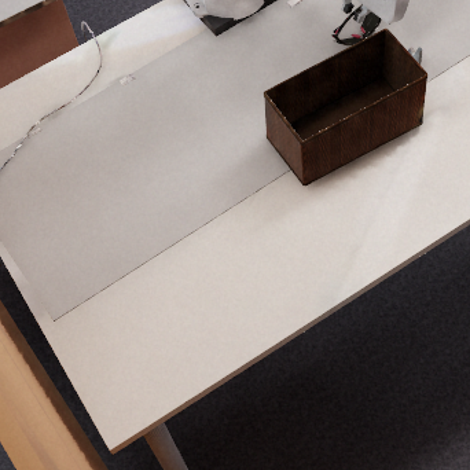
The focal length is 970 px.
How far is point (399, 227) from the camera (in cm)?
176.1
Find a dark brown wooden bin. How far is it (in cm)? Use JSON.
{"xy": [327, 116], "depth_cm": 187.9}
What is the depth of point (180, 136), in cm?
188.9
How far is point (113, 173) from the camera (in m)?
1.86
